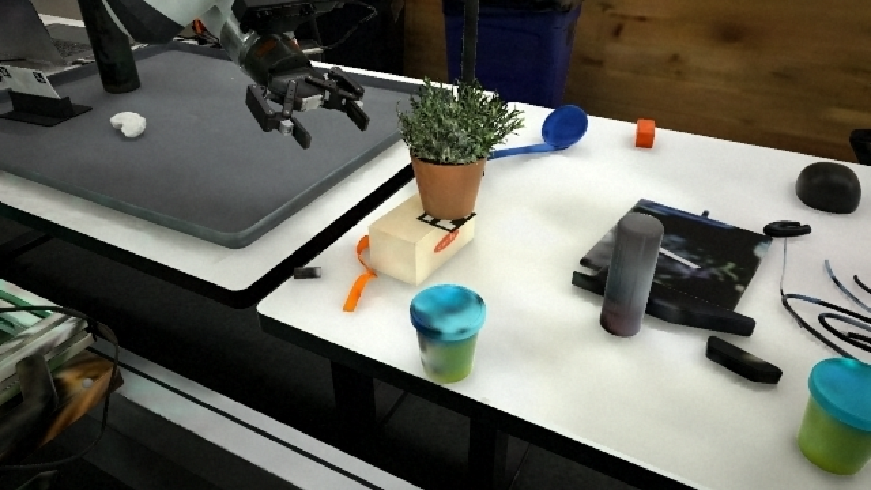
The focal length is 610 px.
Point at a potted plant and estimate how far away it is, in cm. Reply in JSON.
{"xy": [447, 177], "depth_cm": 68.7}
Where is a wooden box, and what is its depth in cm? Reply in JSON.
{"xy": [411, 234], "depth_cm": 70.8}
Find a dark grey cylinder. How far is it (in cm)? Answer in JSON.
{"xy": [644, 242], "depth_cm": 58.4}
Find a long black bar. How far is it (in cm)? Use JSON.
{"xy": [667, 306], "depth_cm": 66.0}
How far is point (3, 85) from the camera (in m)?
1.312
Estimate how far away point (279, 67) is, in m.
0.779
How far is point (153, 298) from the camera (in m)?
1.906
